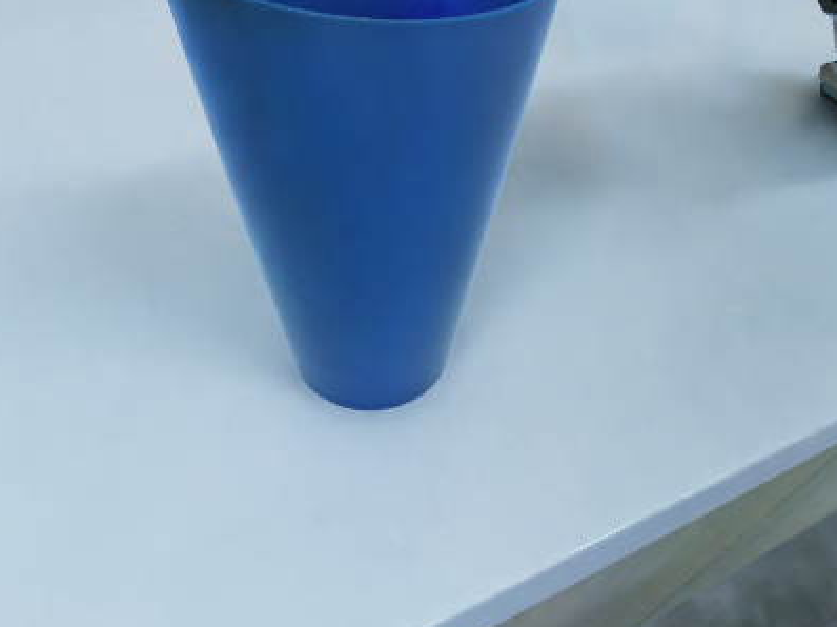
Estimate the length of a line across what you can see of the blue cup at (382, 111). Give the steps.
Actual size: about 7.5 cm
Edge pixels: (223, 164), (540, 59)
Apparent size = sqrt((540 - 223)^2 + (164 - 59)^2) = 334 px
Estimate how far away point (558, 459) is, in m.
0.22
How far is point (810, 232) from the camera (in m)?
0.34
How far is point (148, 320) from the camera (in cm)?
23.6
